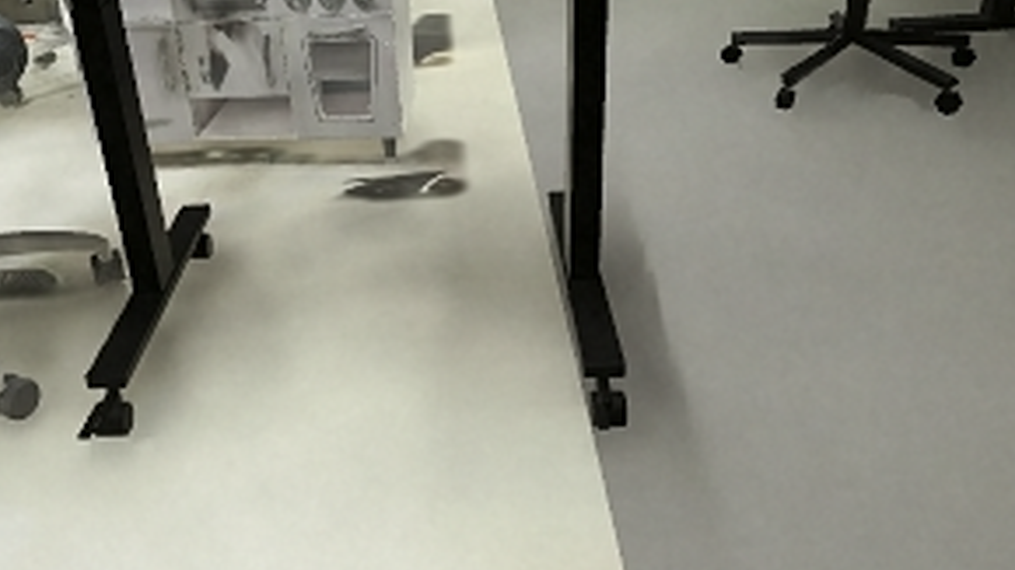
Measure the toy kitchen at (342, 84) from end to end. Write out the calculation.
Physical size ~ 29.2 cm
Edges: (336, 14), (347, 139)
Size in pixels = sqrt((347 - 336)**2 + (139 - 14)**2) = 125 px
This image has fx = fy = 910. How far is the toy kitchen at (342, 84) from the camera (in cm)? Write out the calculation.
Depth = focal length * physical size / size in pixels = 910 * 29.2 / 125 = 212.6 cm
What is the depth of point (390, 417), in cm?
135.8
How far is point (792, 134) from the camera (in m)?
2.160
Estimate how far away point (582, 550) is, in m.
1.113
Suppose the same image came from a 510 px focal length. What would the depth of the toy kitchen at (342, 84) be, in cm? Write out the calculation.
Depth = focal length * physical size / size in pixels = 510 * 29.2 / 125 = 119.1 cm
